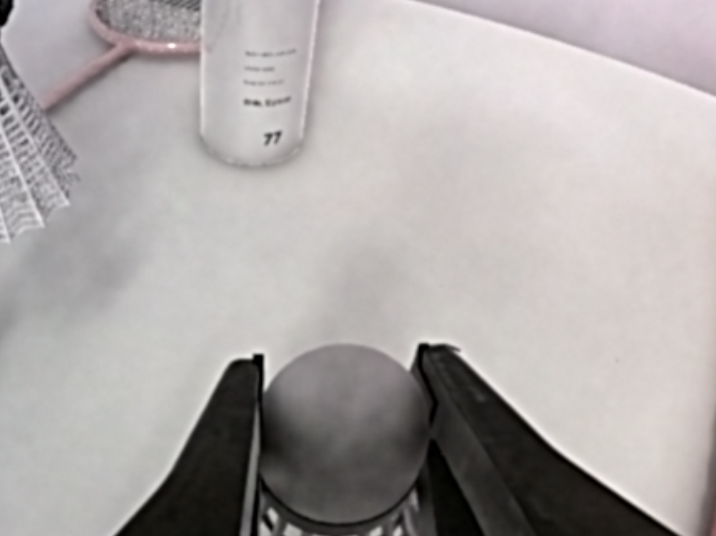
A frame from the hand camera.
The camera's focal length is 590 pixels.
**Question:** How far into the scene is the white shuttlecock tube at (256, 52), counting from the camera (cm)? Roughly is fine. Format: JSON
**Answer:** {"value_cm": 29}

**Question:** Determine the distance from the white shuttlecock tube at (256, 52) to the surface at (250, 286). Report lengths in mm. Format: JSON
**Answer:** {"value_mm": 121}

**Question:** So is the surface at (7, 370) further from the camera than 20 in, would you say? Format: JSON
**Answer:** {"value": false}

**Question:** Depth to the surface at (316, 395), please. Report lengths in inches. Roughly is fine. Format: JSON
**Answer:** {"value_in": 3}

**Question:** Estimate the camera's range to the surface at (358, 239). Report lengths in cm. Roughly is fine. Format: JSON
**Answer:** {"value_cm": 32}

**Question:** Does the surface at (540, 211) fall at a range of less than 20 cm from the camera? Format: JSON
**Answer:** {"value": false}

